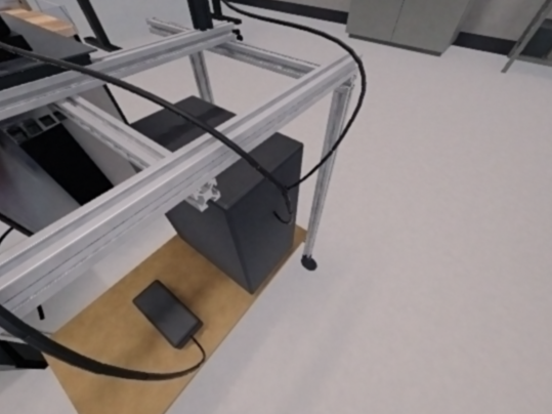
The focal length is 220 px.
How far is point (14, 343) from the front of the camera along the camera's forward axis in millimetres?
520

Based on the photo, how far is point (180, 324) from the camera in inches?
16.04

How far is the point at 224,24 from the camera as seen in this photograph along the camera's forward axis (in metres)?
0.345

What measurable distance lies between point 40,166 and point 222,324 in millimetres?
536

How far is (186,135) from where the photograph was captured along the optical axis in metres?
0.337

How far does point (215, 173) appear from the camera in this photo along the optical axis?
0.525 ft

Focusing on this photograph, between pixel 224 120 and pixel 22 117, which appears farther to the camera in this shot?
pixel 22 117

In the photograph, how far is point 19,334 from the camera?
7.7cm

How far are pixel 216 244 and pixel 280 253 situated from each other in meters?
0.165

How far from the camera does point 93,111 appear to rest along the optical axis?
0.730 feet

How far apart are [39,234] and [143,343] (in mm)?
428

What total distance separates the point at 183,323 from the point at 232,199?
0.994 feet

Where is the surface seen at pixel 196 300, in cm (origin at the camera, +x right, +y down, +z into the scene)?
(-17.5, 20.5, 47.1)

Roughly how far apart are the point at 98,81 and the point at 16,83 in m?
0.065

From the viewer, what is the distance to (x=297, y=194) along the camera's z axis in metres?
0.399

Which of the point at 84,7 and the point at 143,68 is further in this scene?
the point at 84,7

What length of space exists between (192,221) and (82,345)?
1.107 ft

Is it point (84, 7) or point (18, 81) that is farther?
point (84, 7)

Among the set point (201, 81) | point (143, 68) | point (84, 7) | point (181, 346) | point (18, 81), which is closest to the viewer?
point (18, 81)

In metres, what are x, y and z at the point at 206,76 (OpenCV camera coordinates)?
(-0.139, -0.256, 0.454)

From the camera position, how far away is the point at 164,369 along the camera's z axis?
0.392m

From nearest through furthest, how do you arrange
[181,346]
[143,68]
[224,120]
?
1. [143,68]
2. [224,120]
3. [181,346]

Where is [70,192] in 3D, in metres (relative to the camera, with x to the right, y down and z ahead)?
(-0.526, -0.036, 0.575)
